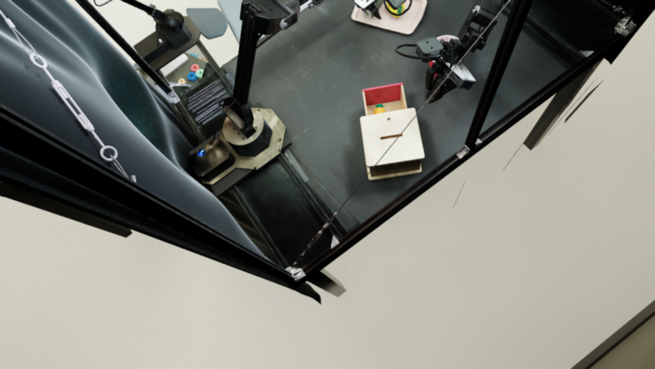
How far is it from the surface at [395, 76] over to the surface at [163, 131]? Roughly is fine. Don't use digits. Seventy-one centimetres.
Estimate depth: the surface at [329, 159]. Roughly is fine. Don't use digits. One hundred twenty-one centimetres.
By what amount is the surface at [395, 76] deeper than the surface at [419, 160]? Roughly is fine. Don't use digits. Nineteen centimetres.
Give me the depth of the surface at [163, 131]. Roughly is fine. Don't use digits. One hundred eleven centimetres.
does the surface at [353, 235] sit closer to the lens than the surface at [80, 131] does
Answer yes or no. No.
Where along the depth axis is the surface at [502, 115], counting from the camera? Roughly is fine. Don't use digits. One hundred sixteen centimetres.
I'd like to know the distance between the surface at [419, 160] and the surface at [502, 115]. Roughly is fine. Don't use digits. Thirty-one centimetres.
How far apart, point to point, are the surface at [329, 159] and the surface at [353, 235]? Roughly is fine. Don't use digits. Twenty-five centimetres.
